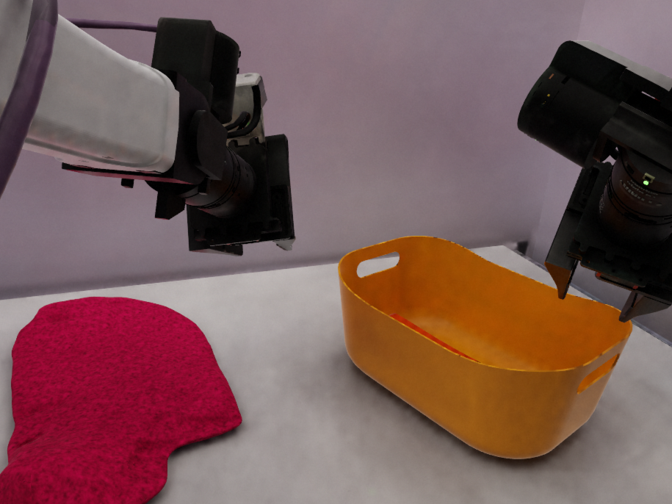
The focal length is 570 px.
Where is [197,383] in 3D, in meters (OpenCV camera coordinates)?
(-0.150, 0.143, 0.619)

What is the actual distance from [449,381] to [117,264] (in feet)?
1.776

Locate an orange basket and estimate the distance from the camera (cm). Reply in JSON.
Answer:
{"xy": [524, 337], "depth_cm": 69.7}

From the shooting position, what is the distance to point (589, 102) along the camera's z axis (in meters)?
0.366

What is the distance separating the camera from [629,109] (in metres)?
0.351

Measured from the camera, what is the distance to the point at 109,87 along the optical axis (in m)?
0.264

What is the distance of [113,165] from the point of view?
0.301 m

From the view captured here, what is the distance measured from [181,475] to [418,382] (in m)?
0.244

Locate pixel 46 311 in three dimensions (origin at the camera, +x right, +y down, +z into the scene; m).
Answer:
(-0.358, 0.074, 0.714)

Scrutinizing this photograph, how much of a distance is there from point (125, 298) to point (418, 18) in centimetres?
59.5

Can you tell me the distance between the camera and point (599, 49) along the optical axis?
0.375 metres

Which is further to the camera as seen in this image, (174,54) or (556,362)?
(556,362)

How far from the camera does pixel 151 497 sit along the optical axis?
19.11 inches

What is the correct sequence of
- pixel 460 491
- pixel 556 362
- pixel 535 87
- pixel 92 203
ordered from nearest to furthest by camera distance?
pixel 535 87
pixel 460 491
pixel 556 362
pixel 92 203

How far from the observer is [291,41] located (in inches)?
32.20

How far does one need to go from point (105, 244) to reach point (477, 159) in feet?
2.069

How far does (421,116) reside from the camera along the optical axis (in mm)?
936

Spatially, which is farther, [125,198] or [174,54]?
[125,198]
